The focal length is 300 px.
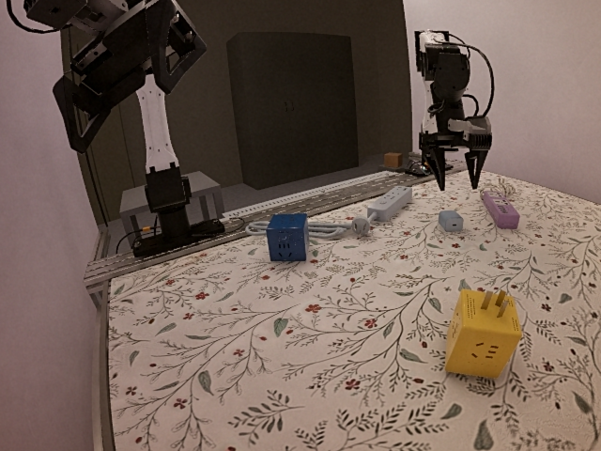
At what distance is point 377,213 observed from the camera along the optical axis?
1.903 ft

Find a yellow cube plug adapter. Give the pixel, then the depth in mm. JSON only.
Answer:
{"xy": [478, 325], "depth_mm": 216}

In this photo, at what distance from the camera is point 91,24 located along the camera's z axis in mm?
179

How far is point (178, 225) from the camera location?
0.562 m

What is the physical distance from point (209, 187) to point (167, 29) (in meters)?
0.766

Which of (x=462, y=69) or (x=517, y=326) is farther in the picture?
(x=462, y=69)

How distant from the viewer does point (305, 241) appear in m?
0.472

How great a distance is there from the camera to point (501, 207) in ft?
1.726

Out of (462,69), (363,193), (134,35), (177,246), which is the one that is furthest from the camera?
(363,193)

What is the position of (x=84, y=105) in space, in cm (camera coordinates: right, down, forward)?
(-20.2, -11.2, 21.7)

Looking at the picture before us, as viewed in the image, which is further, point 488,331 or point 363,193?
point 363,193

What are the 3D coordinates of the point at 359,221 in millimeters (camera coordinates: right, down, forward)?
(104, -8, 528)

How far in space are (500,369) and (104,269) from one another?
2.149 ft

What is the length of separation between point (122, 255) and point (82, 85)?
1.485 feet

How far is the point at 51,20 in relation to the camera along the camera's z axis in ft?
0.433

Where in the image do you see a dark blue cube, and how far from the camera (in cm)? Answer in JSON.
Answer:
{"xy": [285, 231], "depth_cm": 45.5}

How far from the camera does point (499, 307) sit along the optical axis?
0.231 m

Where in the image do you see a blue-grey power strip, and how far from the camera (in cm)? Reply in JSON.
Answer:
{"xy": [380, 211], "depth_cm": 57.4}

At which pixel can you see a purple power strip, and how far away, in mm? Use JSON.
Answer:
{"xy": [499, 206], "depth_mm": 532}

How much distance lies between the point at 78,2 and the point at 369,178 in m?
0.847

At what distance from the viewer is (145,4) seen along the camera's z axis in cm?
17.4

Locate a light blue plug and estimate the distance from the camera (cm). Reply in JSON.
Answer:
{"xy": [454, 224], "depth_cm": 50.8}
